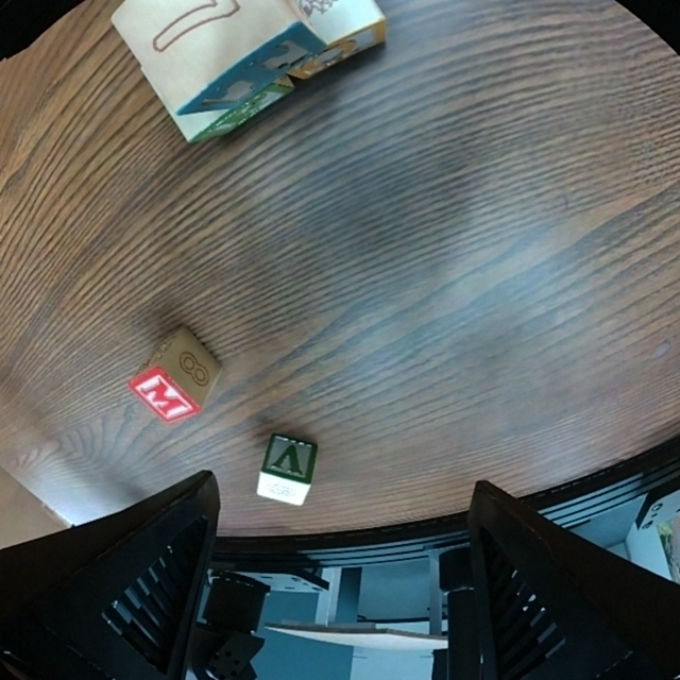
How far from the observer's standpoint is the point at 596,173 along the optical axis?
0.10 metres

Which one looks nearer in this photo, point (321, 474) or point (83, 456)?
point (321, 474)

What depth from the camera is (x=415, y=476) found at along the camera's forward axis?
21.8 centimetres

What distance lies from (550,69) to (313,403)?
0.598 feet

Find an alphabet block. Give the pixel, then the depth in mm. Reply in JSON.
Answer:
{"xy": [174, 366], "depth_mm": 146}

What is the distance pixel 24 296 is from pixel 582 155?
0.992ft

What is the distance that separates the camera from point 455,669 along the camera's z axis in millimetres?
171

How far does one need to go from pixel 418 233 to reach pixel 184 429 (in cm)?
19.2

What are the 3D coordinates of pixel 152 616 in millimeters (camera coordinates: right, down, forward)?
(-43, 64, 55)

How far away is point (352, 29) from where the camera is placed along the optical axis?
2.39 inches

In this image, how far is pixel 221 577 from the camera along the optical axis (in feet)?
0.98

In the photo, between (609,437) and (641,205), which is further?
(609,437)

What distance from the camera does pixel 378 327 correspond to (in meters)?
0.15

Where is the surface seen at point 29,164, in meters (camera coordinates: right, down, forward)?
(-0.154, -0.087, 0.111)

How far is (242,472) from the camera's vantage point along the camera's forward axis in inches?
9.48

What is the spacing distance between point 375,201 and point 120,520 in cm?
11.9

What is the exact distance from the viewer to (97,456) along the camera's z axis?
0.912 feet

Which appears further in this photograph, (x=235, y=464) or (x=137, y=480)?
(x=137, y=480)
